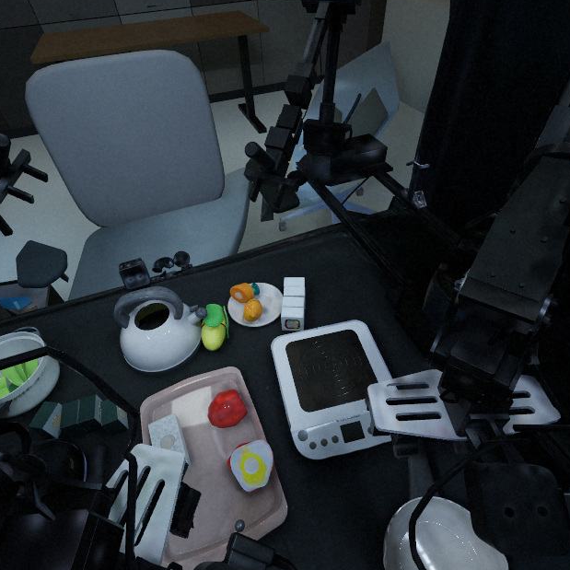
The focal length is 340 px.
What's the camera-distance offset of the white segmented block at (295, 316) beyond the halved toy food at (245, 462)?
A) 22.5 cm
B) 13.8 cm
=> B)
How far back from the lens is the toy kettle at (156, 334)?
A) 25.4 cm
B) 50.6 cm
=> B)
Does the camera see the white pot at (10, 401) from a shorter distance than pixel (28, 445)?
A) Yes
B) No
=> B)
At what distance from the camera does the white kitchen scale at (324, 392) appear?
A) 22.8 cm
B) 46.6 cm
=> B)
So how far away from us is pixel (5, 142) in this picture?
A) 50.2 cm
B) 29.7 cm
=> A)
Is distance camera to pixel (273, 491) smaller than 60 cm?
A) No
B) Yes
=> B)
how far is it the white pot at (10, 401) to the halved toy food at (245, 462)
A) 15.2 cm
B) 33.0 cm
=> B)
